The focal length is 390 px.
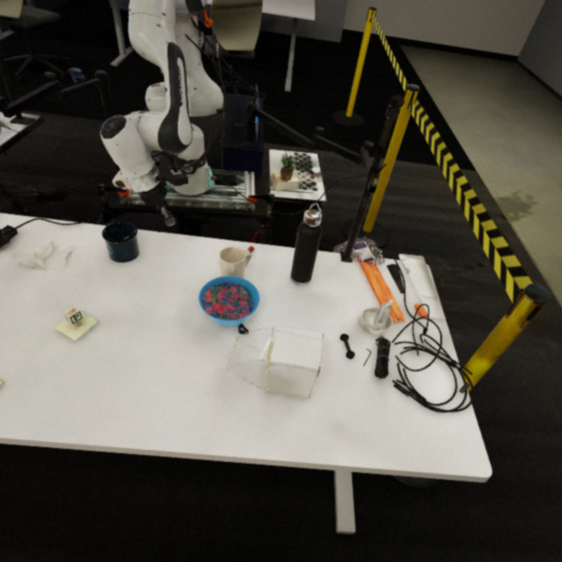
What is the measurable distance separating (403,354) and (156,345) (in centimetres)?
70.8

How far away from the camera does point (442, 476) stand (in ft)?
3.066

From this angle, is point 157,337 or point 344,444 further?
point 157,337

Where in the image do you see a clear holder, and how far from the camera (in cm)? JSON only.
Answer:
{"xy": [293, 361], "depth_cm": 94.1}

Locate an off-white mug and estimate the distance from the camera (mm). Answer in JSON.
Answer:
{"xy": [234, 265], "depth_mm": 1213}

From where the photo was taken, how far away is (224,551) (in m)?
1.430

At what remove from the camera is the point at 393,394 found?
106.3 centimetres

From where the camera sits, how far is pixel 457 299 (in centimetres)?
245.9

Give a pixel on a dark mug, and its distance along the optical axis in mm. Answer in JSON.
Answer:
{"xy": [114, 242], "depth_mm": 1237}

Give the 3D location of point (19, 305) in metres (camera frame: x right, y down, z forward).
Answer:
(-0.741, 0.069, 1.147)

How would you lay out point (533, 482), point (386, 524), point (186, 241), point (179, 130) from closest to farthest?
point (179, 130) → point (186, 241) → point (386, 524) → point (533, 482)

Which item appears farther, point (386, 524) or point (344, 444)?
point (386, 524)

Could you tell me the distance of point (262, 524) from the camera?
4.917ft

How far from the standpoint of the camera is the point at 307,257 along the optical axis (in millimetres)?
1222

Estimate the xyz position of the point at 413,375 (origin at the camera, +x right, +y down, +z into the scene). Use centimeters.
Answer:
(37.9, 26.8, 111.2)

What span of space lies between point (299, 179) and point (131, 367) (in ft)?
3.463

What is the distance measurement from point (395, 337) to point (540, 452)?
125.2 centimetres

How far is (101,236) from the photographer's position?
1.382m

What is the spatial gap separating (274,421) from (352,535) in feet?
2.827

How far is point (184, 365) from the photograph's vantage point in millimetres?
1062
